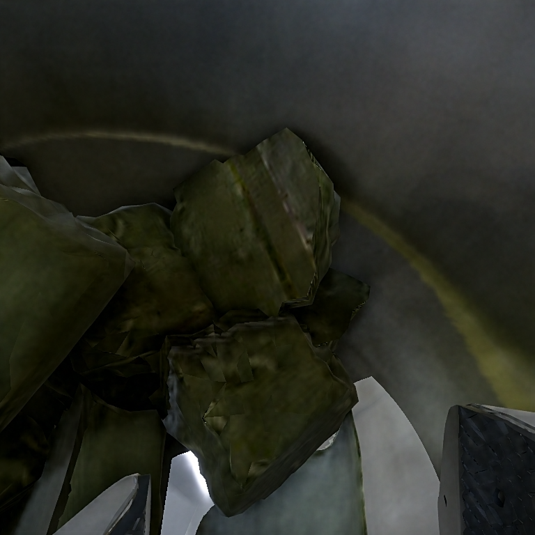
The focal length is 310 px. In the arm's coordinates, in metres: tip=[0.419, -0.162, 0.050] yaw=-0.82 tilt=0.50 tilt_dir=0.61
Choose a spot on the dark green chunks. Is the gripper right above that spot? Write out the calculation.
Dark green chunks: pixel (228, 209)
Spot straight below the gripper: (282, 485)
Gap right in the image ≈ -0.019 m
Gap up in the image ≈ 0.070 m
Image right, in the arm's axes = (cos(yaw), sin(yaw)) = (cos(-0.82), sin(-0.82)) = (0.682, -0.731)
Image up, in the arm's axes = (-sin(yaw), cos(yaw)) = (0.731, 0.682)
Move = gap right × image right + gap up × image up = -0.019 × (0.682, -0.731) + 0.070 × (0.731, 0.682) = (0.038, 0.062) m
New position = tip + move = (0.419, -0.162) + (0.038, 0.062) = (0.457, -0.100) m
Distance to move = √(0.038² + 0.062²) = 0.073 m
Lined up (within 0.02 m)? 0.073 ≥ 0.02, so no
